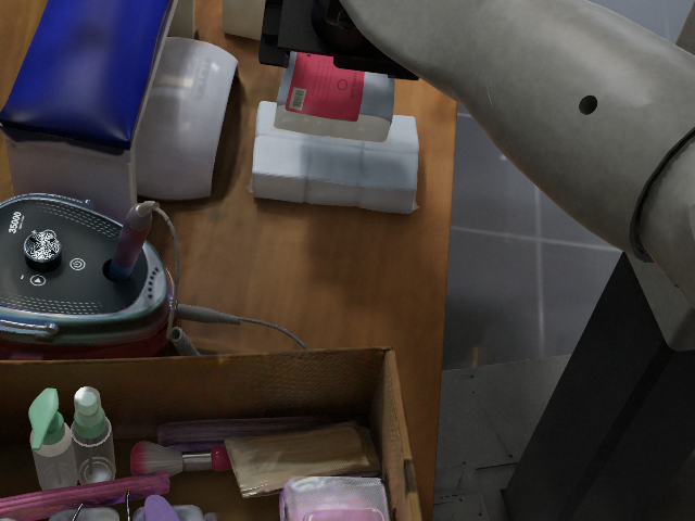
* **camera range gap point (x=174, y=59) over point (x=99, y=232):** 13.9 cm
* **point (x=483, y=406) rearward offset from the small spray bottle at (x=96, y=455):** 76.5 cm
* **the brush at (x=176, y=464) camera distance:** 87.2 cm
